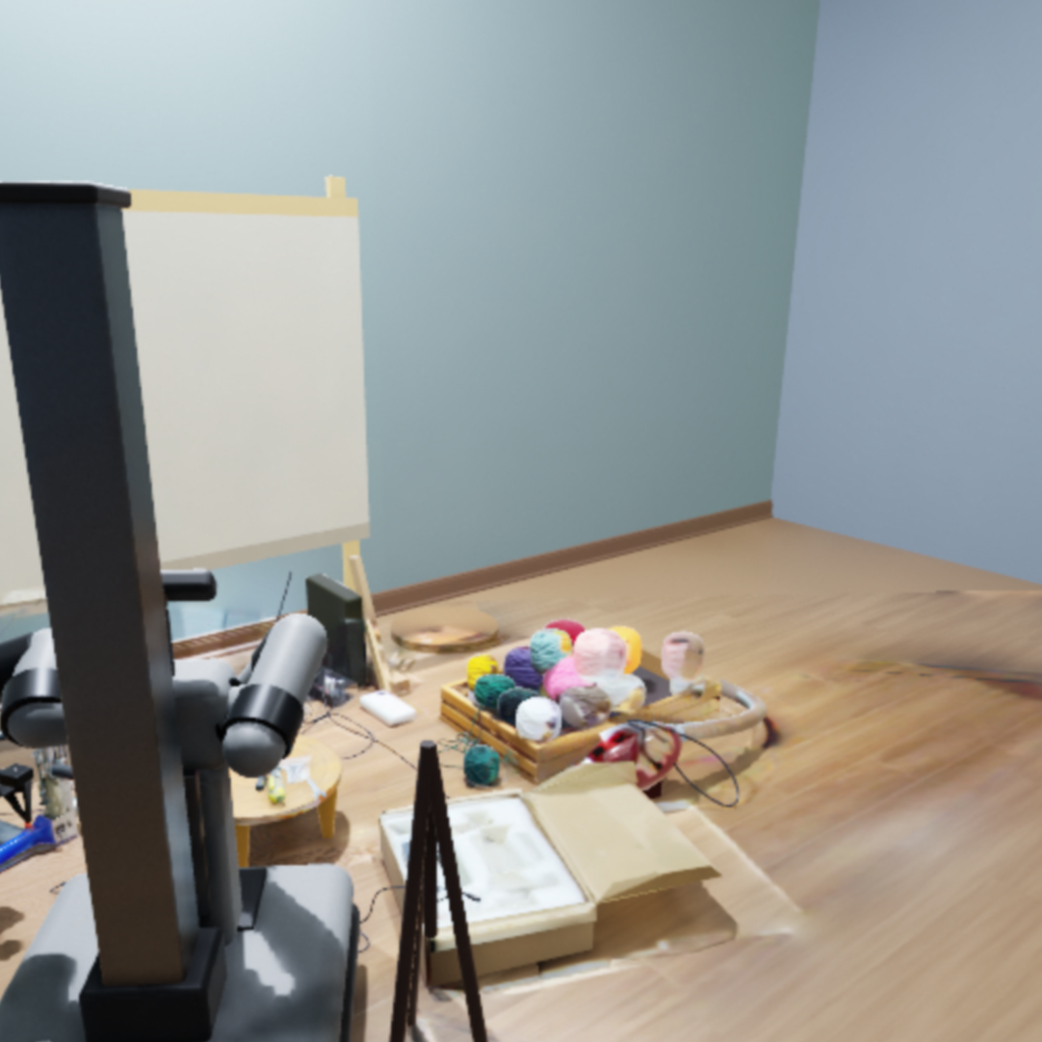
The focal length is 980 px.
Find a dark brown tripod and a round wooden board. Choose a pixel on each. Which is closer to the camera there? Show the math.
Dark brown tripod: pixel (423, 893), depth ≈ 137.1 cm
Round wooden board: pixel (427, 635), depth ≈ 305.8 cm
Compare the depths: 137.1 < 305.8
Closer to the camera: dark brown tripod
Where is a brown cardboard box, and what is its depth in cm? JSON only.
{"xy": [620, 820], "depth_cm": 195.5}
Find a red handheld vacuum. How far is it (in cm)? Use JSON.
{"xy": [654, 756], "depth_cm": 213.1}
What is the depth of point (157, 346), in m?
2.27
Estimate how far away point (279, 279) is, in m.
2.42
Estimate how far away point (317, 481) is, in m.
2.63
